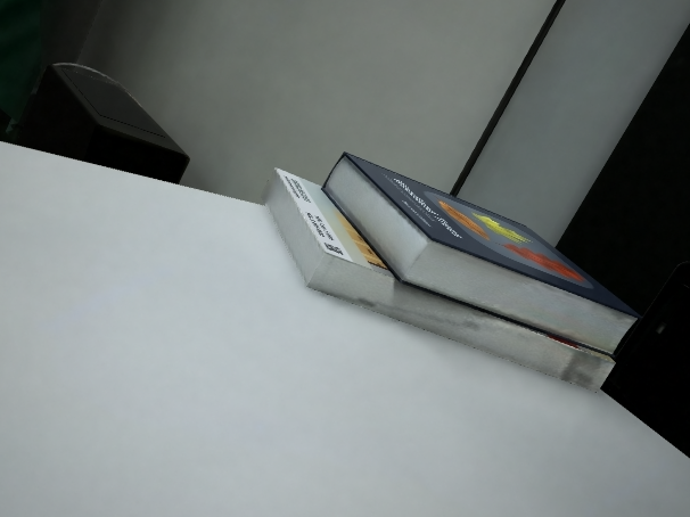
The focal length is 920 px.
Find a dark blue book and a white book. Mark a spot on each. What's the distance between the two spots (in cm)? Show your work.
Dark blue book: pixel (427, 235), depth ≈ 71.2 cm
White book: pixel (323, 229), depth ≈ 76.0 cm
Difference across the image ≈ 8.0 cm
Depth difference = 76.0 − 71.2 = 4.8 cm
Straight-line distance = √(difference across the image² + depth difference²) = √(8.0² + 4.8²) = 9.3 cm
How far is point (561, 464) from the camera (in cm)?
62.1
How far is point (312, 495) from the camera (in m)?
0.435
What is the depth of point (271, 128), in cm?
194.0
